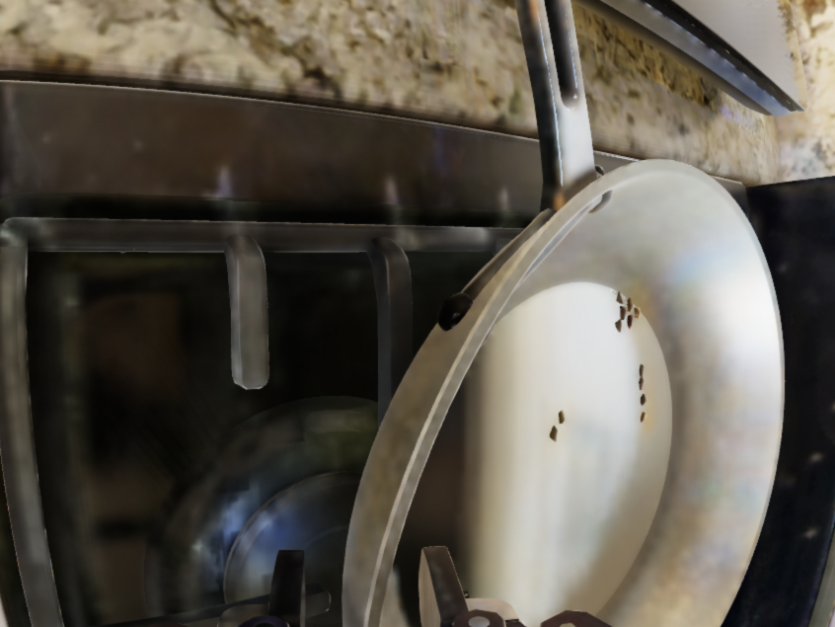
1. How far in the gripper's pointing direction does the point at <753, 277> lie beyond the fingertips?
3.0 inches
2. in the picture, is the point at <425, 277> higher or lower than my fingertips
Higher
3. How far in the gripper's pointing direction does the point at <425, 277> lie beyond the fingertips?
3.7 inches
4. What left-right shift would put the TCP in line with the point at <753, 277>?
Right: 7.6 inches
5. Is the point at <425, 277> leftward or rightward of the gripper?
Right
